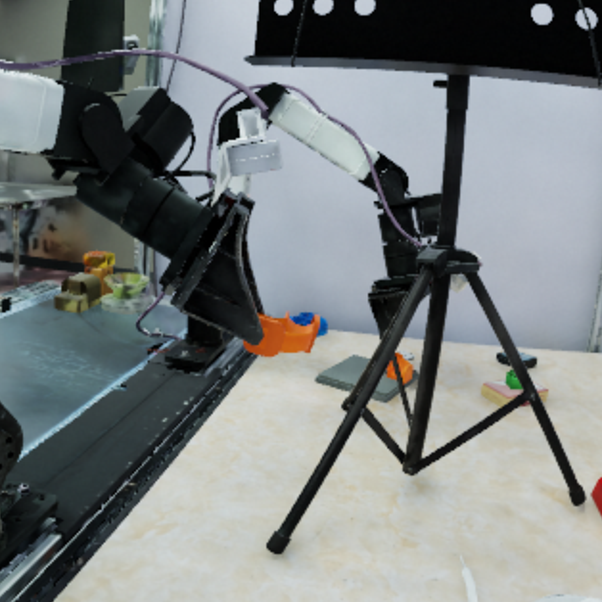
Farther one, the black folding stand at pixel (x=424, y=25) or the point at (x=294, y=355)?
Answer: the point at (x=294, y=355)
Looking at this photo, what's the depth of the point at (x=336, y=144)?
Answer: 876 millimeters
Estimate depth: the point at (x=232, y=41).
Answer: 1161 millimeters
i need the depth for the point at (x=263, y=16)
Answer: 542 millimeters
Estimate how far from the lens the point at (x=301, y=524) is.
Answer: 561 millimeters
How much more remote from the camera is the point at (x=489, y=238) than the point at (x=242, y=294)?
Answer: 683 millimeters
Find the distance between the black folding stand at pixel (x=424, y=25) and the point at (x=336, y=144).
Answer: 390 millimeters
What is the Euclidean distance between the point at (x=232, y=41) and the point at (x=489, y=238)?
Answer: 695 millimeters
